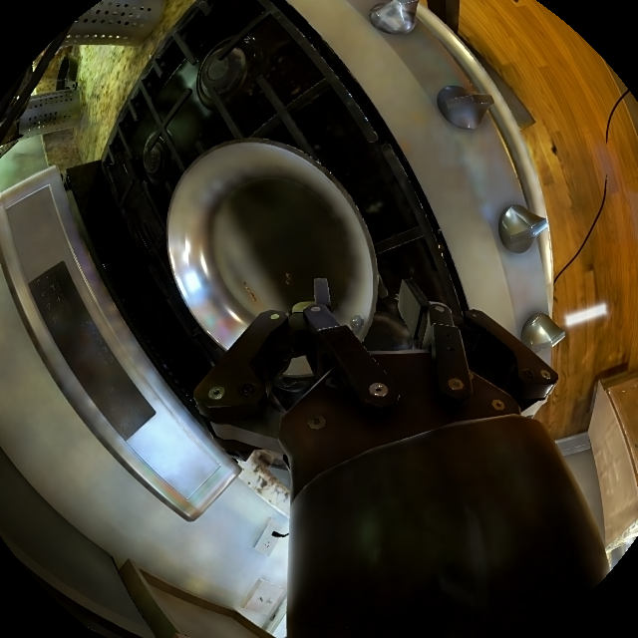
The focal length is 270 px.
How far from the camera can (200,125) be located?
0.288 meters

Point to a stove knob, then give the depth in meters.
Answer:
[524,223], 0.176 meters

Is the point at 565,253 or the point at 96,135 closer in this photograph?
the point at 96,135

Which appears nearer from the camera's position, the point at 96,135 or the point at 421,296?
the point at 421,296

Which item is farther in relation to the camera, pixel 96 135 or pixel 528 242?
pixel 96 135

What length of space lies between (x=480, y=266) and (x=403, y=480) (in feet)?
0.806

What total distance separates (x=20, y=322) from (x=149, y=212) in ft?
1.235

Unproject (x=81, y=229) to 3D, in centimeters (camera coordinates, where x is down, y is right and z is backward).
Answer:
(-18.2, -48.4, -36.5)

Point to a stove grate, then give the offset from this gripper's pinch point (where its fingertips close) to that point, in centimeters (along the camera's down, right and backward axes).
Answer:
(183, 167), offset (-18.5, -21.0, -11.6)

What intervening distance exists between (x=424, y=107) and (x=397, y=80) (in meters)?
0.036

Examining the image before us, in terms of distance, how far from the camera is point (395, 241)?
23.7 cm

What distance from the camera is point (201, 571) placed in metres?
0.428

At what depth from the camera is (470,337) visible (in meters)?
0.116

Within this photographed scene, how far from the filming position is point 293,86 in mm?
221

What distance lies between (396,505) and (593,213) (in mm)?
1384

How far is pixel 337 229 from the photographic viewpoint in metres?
0.248

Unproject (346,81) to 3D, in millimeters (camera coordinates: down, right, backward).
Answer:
(-239, 28, -191)

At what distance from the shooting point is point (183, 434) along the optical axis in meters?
0.413

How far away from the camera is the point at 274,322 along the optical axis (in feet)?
0.366
